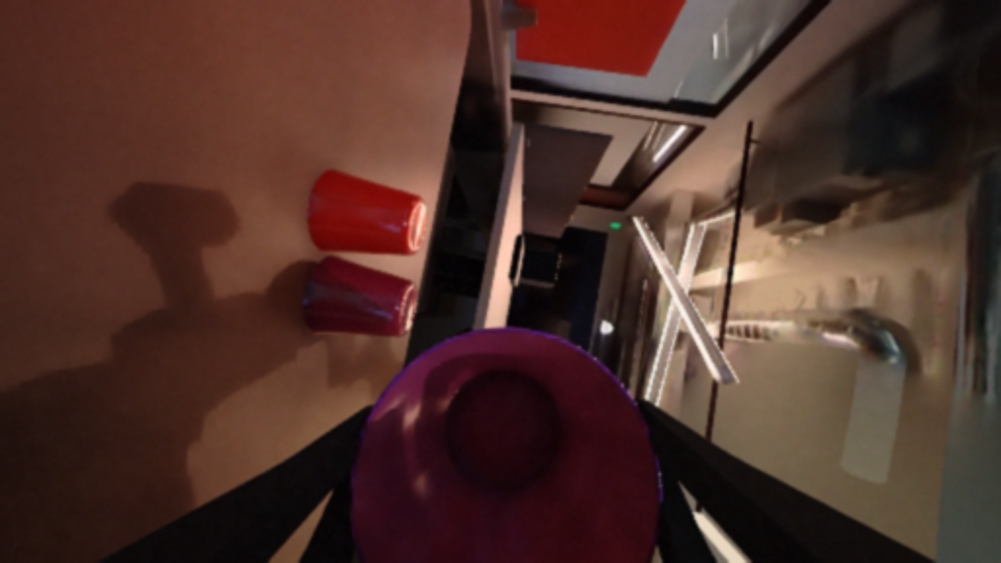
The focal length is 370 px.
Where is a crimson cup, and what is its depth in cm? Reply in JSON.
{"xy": [370, 309], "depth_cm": 32.5}
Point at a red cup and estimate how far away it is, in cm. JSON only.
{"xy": [393, 225], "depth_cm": 30.9}
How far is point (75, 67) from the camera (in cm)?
14.5
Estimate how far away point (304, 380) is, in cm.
34.6
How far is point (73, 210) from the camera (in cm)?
15.2
